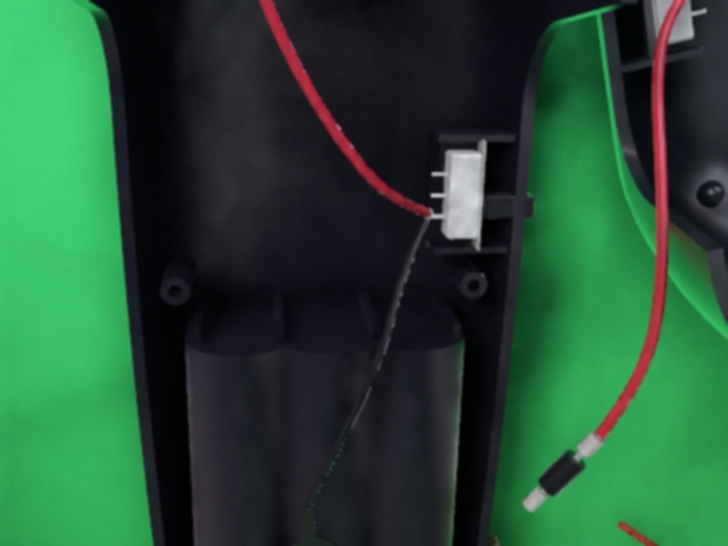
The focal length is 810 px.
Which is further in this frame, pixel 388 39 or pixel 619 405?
pixel 388 39

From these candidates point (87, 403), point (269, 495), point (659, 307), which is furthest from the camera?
point (87, 403)

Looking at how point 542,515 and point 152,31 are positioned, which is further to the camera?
point 542,515

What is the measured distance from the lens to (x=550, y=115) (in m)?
0.135

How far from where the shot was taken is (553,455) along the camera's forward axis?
0.153m

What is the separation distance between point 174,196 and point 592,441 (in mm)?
71

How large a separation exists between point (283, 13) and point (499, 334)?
61 millimetres

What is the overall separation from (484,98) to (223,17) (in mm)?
42

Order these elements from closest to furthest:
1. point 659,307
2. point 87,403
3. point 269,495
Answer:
1. point 659,307
2. point 269,495
3. point 87,403

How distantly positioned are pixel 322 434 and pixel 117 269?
49 mm

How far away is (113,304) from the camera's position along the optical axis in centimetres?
14.3

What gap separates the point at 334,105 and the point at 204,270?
0.113ft

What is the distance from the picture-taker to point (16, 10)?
0.422ft

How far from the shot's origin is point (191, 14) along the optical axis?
0.120 metres

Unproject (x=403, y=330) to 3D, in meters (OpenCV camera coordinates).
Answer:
(0.006, 0.009, 0.126)

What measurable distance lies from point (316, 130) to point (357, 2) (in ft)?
0.069

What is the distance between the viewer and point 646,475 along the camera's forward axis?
0.155 metres

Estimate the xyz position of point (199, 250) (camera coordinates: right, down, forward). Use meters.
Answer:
(-0.027, -0.004, 0.131)

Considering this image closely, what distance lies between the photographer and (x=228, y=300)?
136mm

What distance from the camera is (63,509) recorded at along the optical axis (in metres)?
0.155

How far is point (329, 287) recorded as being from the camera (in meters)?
0.140

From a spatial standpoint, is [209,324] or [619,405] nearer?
[619,405]

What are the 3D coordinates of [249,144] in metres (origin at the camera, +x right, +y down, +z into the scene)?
(-0.019, -0.021, 0.130)
